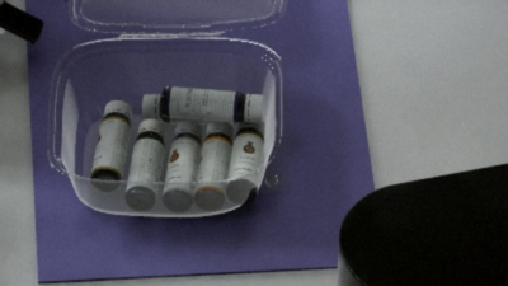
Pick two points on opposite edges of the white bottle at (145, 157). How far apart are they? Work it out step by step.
True size ≈ 2.3 cm
Edges: (132, 155), (162, 160)
Size in pixels = √((162 − 132)² + (160 − 155)²) = 30 px
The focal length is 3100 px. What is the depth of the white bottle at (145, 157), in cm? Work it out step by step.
Depth = focal length × true size / size in pixels = 3100 × 2.3 / 30 = 237.7 cm
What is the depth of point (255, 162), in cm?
235.9
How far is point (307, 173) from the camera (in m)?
2.387
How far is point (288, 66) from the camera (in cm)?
246.2
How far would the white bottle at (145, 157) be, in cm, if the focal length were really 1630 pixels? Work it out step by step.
Depth = focal length × true size / size in pixels = 1630 × 2.3 / 30 = 125.0 cm
